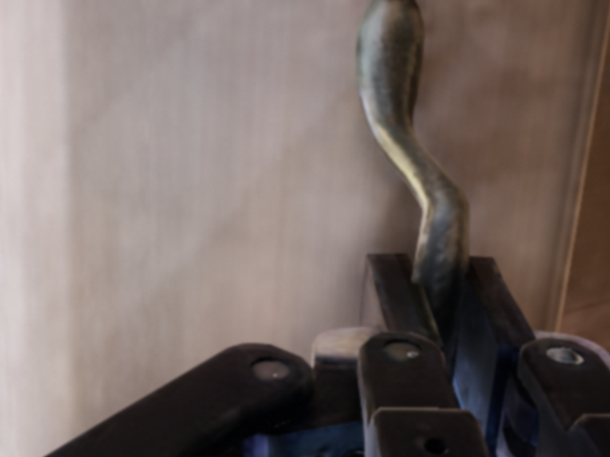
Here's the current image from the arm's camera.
**What is the depth value of point (x=476, y=8)? Roughly is fine.**
About 7 inches.

**Tell me which of point (x=578, y=81) and point (x=386, y=32) sits nearer to the lens.**
Point (x=386, y=32).

**Please determine how far apart point (x=95, y=30) and point (x=554, y=319) are. Roughly is fine.**
About 5 inches.

**How much is the distance from point (x=66, y=287) to point (x=578, y=81)? Roughly is fine.**
About 4 inches.

